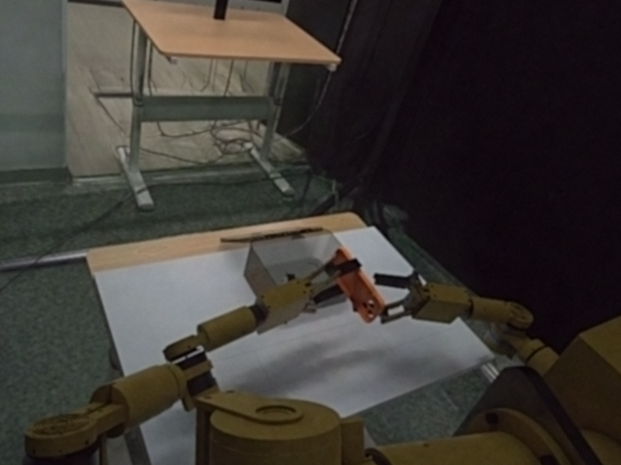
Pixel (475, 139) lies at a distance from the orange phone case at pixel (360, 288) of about 1.28 m.
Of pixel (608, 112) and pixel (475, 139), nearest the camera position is pixel (608, 112).
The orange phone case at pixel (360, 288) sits 1.03 m from the camera.
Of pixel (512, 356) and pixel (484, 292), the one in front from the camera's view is pixel (512, 356).
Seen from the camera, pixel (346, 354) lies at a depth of 1.12 m.
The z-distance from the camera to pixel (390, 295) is 1.31 m.
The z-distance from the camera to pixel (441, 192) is 2.26 m.
